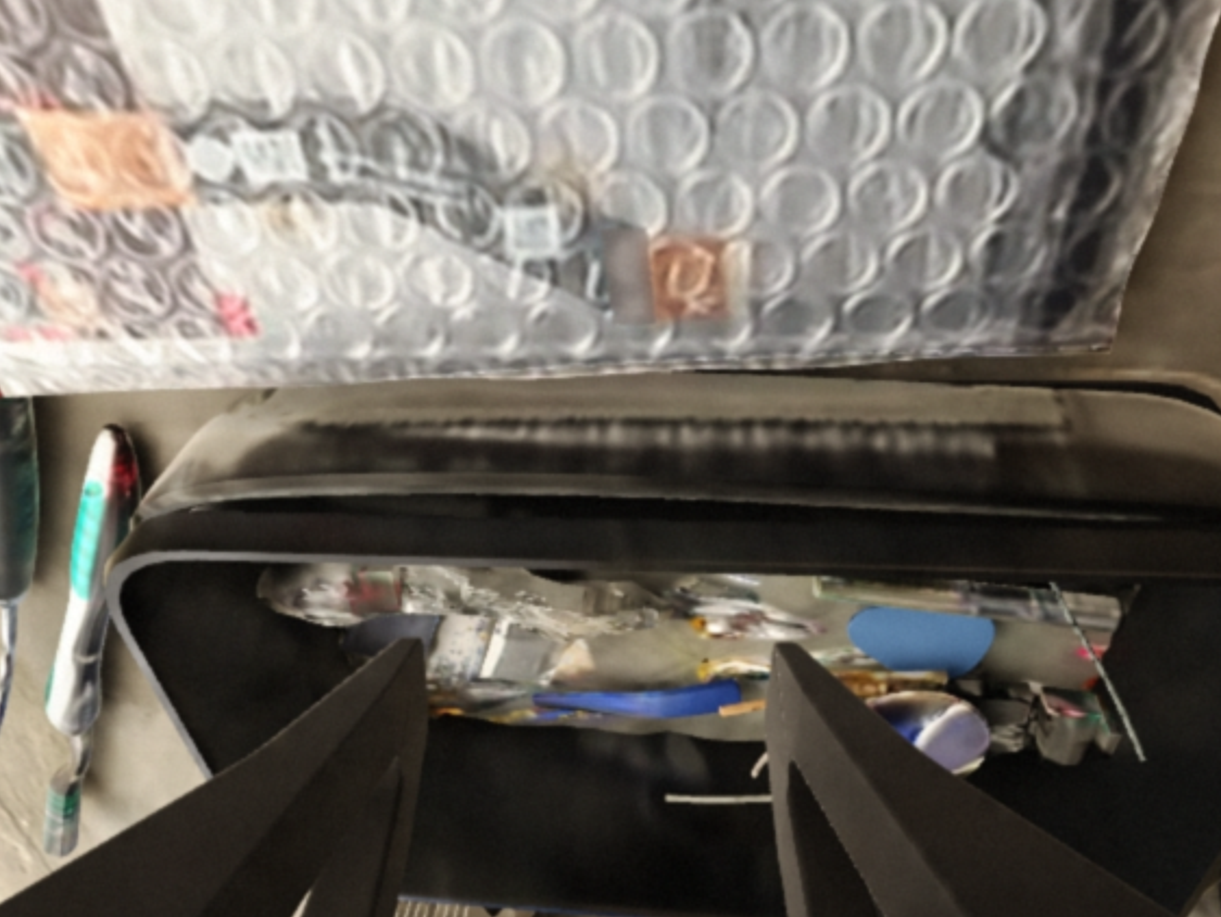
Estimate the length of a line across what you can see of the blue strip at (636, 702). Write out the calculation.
Physical size ≈ 4.4 cm
Endpoints: (560, 709), (740, 694)
Size in pixels = √((740 - 560)² + (709 - 694)²) = 181 px
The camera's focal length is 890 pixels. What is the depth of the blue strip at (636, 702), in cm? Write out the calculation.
Distance = focal length · physical size / size in pixels = 890 · 4.4 / 181 = 21.6 cm
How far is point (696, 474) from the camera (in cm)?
14.0
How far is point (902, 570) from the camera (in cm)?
12.6
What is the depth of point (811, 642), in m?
0.198
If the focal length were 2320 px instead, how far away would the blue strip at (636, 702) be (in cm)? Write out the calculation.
Distance = focal length · physical size / size in pixels = 2320 · 4.4 / 181 = 56.4 cm
